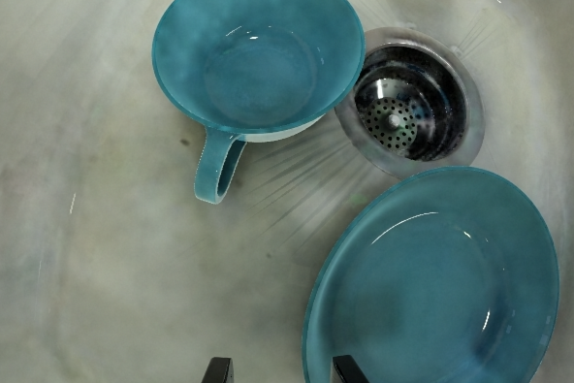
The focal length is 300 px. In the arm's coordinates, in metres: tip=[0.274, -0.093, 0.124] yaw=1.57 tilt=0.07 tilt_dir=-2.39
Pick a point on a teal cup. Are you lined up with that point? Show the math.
Teal cup: pixel (234, 20)
Where the gripper would land: (281, 328)
Error right in the picture ≈ -0.027 m
Error up in the picture ≈ 0.180 m
Picture right, in the arm's axes = (cos(yaw), sin(yaw)) = (cos(1.57), sin(1.57)) = (0.001, 1.000)
Picture up, in the arm's axes = (-sin(yaw), cos(yaw)) = (-1.000, 0.001)
Move = error right * picture right + error up * picture up = -0.027 * (0.001, 1.000) + 0.180 * (-1.000, 0.001) = (-0.180, -0.027) m
New position = tip + move = (0.274, -0.093) + (-0.180, -0.027) = (0.094, -0.120) m
Length of the move = sqrt((-0.180)^2 + (-0.027)^2) = 0.182 m
Lined up (within 0.02 m)? 0.182 >= 0.02, so no
